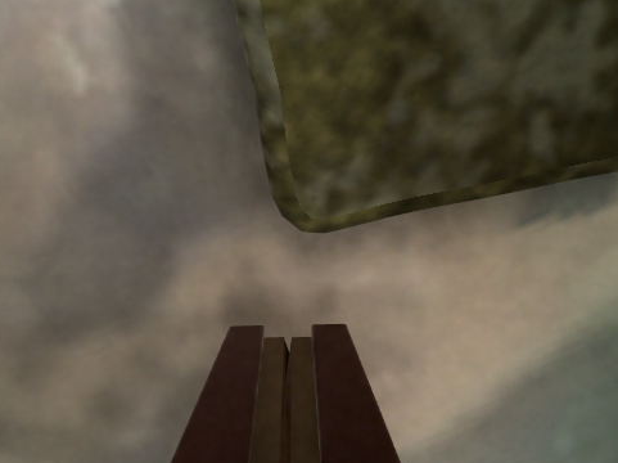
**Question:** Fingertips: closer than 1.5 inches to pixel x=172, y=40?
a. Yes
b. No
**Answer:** b

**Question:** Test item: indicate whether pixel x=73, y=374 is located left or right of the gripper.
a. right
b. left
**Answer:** b

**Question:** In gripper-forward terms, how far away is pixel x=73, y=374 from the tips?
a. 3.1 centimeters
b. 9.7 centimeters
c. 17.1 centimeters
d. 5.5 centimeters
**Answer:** a

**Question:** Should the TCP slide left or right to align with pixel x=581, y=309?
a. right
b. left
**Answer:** a

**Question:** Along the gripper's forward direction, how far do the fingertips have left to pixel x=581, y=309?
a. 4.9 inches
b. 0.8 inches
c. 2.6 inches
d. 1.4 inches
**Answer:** d

